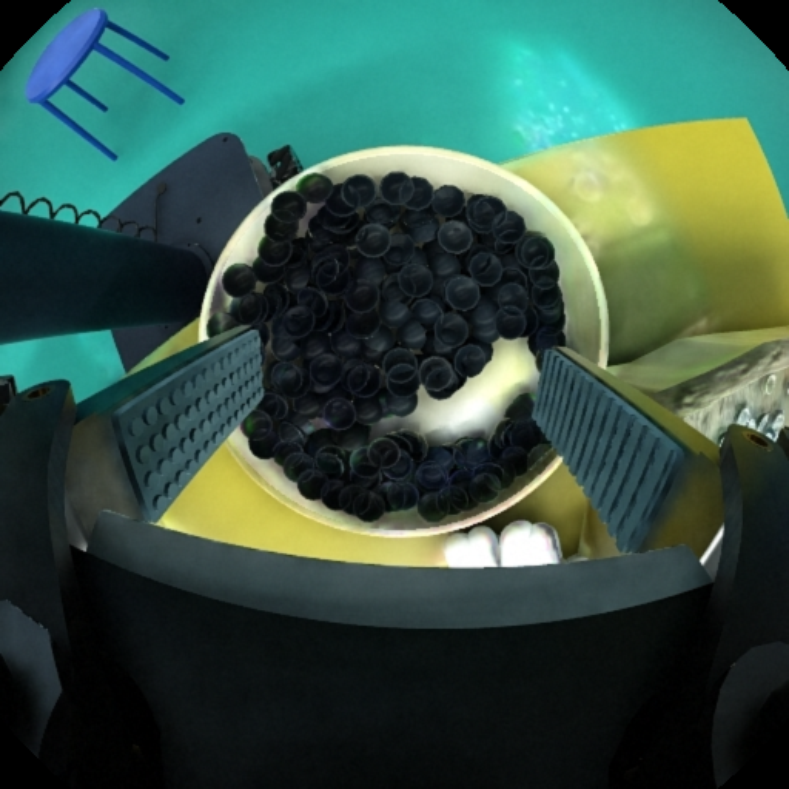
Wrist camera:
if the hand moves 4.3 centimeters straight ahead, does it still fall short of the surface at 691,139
yes

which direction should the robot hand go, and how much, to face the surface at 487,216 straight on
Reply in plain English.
The offset is 4 centimeters right and 5 centimeters up.

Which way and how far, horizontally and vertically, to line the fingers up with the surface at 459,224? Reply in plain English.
Needs 3 centimeters right and 5 centimeters up to point at the surface at 459,224.

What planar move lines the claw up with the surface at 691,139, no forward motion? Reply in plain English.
The move is 20 centimeters right and 15 centimeters up.

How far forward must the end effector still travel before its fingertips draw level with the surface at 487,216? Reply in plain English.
About 6 centimeters.

